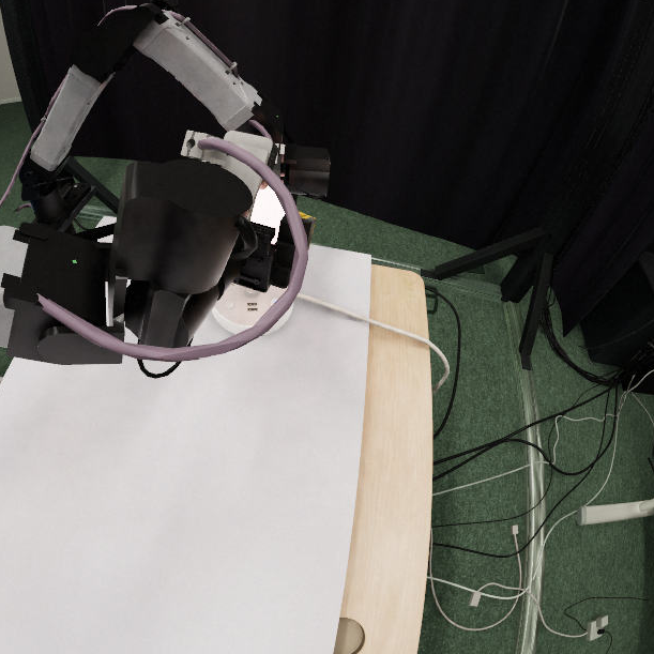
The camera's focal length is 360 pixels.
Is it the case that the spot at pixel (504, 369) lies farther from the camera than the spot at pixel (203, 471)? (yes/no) Yes.
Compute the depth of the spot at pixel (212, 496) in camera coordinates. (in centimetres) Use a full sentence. The spot at pixel (212, 496) has a depth from the camera of 35.3 cm.
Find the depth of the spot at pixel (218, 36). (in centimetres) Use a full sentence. The distance from the camera to the spot at pixel (218, 36) is 108.3 cm.
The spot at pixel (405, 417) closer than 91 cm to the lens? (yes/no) Yes.
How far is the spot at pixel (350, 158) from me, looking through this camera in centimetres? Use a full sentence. The scene depth at the spot at pixel (350, 158) is 141.6 cm.
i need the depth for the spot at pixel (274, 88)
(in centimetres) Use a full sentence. Along the camera's viewing axis, the spot at pixel (274, 88) is 124.1 cm out.
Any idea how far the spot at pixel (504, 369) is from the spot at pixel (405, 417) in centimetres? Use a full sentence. The straight-line distance between the spot at pixel (504, 369) and the spot at pixel (405, 417) is 97.6 cm.
